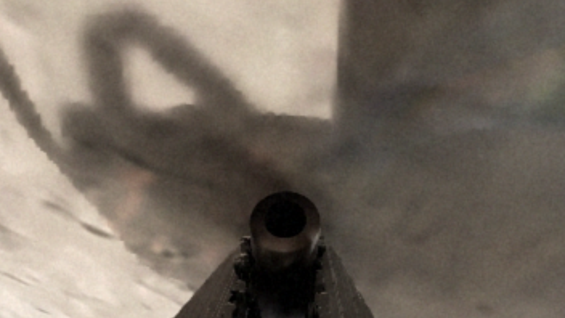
**Guess how far the spot at x=175, y=286 is from the lens. (Unit: millimeters)**
138 millimeters.

**Where along the depth axis is the dark grey hollow cylinder @ x=273, y=222, counting from the camera (millimeters)?**
91 millimeters.

**How far off is the spot at x=180, y=57 from whoever took this picture (millimeters)?**
72 millimeters.

**What's the distance from my viewpoint to the spot at x=483, y=40 (millimeters)?**
57 millimeters.

